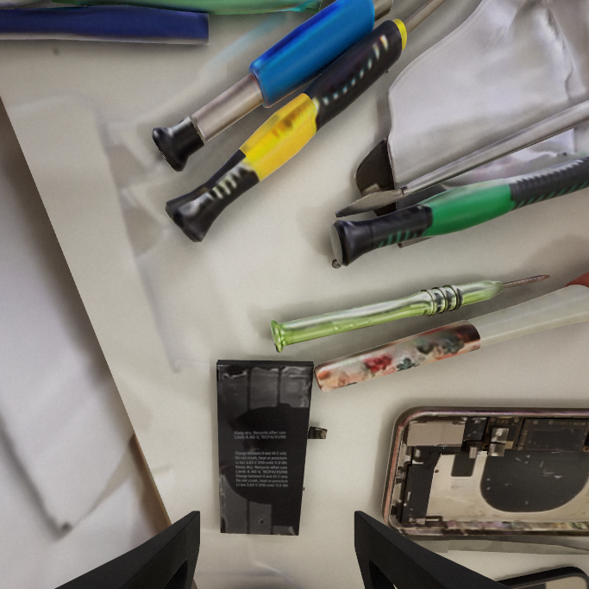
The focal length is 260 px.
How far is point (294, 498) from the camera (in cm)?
13.4
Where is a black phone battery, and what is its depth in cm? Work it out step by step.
Position in the image: (246, 389)
Endpoints: (218, 447), (306, 447)
Apparent span = 306 - 218 = 88 px
Physical span: about 4.3 cm
Distance from the camera = focal length * physical span / apparent span = 260 * 4.3 / 88 = 12.7 cm
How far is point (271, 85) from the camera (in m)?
0.083
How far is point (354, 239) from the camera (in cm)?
9.0
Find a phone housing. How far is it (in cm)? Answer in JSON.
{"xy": [560, 491], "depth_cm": 13.5}
